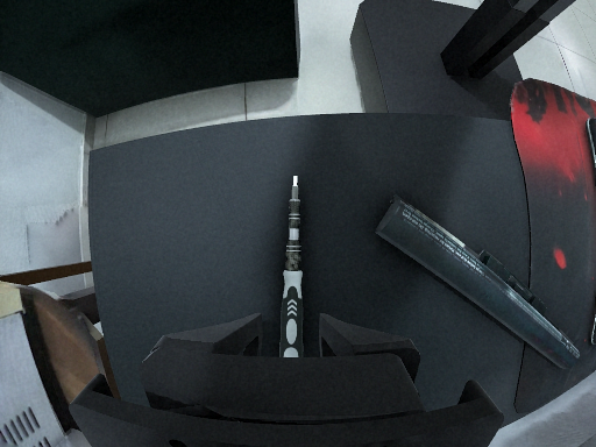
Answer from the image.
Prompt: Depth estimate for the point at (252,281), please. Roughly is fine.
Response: 18 centimetres

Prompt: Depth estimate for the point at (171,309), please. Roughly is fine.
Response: 18 centimetres

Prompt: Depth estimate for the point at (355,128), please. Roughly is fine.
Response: 19 centimetres

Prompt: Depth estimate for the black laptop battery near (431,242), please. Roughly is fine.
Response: 16 centimetres

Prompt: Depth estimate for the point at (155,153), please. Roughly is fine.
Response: 19 centimetres

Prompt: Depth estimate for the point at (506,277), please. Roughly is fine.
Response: 17 centimetres

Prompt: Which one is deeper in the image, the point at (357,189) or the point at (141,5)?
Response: the point at (141,5)

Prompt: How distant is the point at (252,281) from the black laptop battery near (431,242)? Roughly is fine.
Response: 12 centimetres

